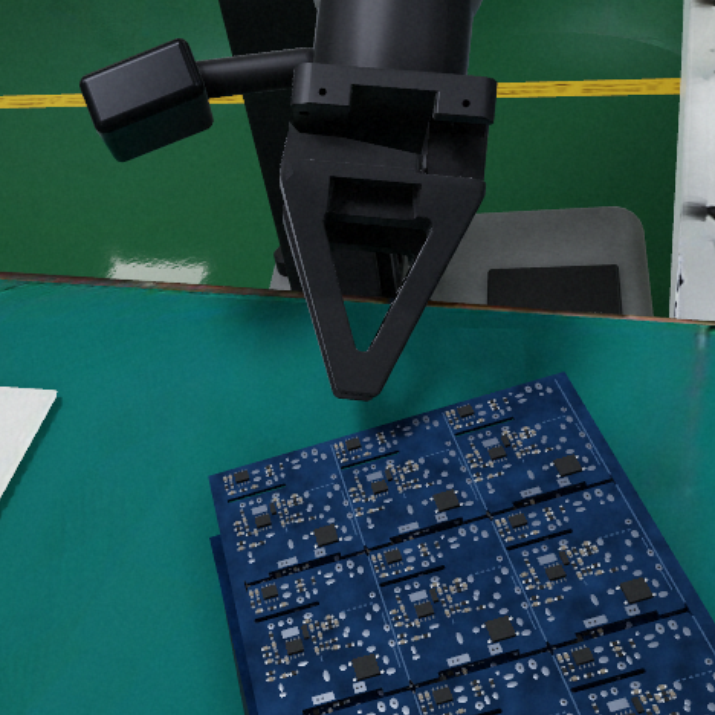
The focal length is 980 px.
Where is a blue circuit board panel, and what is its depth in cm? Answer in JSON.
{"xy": [674, 703], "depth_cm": 27.1}
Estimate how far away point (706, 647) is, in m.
0.28
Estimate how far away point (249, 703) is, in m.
0.30
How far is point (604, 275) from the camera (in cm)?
114.9
